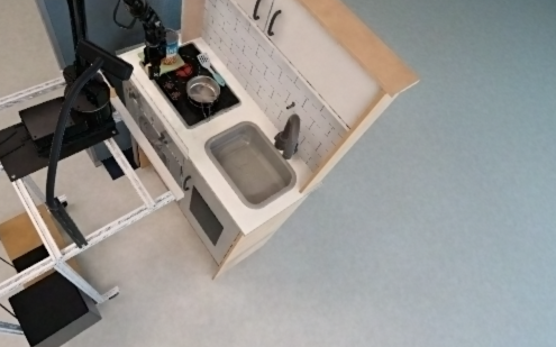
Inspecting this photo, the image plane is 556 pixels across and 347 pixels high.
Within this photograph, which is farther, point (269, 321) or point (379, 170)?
point (379, 170)

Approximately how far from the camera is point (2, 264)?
1268 millimetres

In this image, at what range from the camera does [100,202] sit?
1480 mm

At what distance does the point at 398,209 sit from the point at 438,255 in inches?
11.09

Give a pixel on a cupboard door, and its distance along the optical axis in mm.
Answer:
(297,24), 722 mm

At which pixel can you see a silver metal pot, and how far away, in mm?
(206, 90), 1053 mm

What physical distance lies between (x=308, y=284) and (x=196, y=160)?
2.944 ft

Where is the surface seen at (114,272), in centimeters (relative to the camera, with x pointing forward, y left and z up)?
(137.4, 66.1, -39.9)

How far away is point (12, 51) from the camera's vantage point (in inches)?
66.31

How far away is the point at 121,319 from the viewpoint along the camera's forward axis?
1310 mm

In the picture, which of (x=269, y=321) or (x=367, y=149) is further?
(x=367, y=149)

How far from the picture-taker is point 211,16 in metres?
1.049

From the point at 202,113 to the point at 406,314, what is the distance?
1.284 m

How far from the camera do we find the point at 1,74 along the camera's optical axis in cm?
161.1

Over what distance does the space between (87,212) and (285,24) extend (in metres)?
1.183

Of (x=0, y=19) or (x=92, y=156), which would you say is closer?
(x=92, y=156)

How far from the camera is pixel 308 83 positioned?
2.556 feet

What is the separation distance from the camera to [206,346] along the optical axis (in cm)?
135.8

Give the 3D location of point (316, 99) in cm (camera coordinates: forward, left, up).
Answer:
(88.0, -8.8, 17.8)
